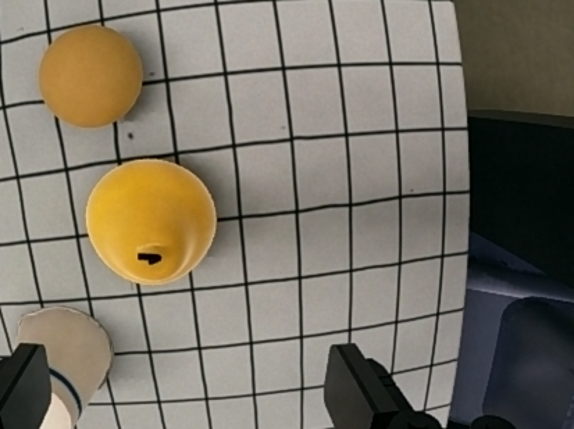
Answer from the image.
<question>Which one is closer up, the yellow pear at (171, 235) or the surface at (36, 168)?</question>
<answer>The yellow pear at (171, 235), by the look of it.</answer>
<question>The surface at (430, 410) is how far from the camera?</question>
<answer>0.364 m or so.</answer>
<question>Identify the one closer to the camera: the surface at (27, 217) or the surface at (456, 218).</question>
<answer>The surface at (27, 217) is the nearer one.</answer>
<question>the surface at (38, 240) further than 0.6 m from cam
Yes or no?</question>
<answer>No</answer>
<question>Can you tell me whether the surface at (520, 204) or the surface at (437, 328) is closer to the camera?</question>
<answer>Should be the surface at (437, 328).</answer>
<question>The yellow pear at (171, 235) to the surface at (456, 218), how far?</question>
<answer>Around 0.213 m, point to point.</answer>
